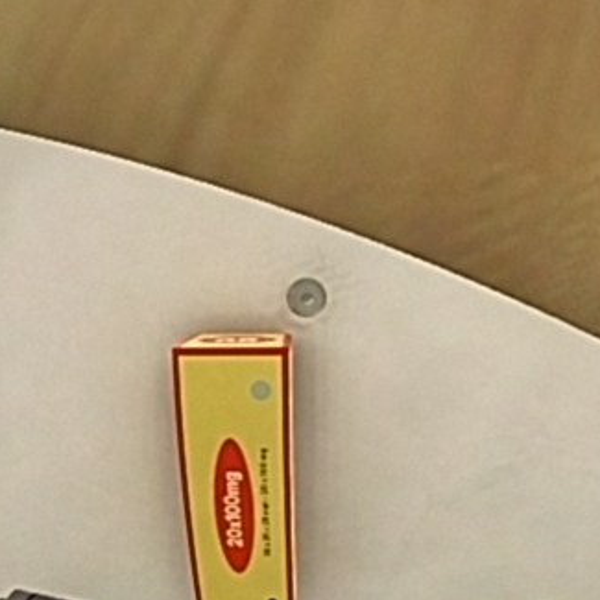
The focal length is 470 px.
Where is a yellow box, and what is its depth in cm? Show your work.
Position in the image: (229, 547)
Endpoints: (180, 483), (293, 481)
Size in pixels = √((293 − 180)² + (483 − 481)²) = 113 px
Real size ≈ 2.8 cm
Depth = focal length × real size ÷ size in pixels = 470 × 2.8 ÷ 113 = 11.6 cm
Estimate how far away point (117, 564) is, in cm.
14.0
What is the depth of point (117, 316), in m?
0.128
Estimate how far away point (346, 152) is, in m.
0.141
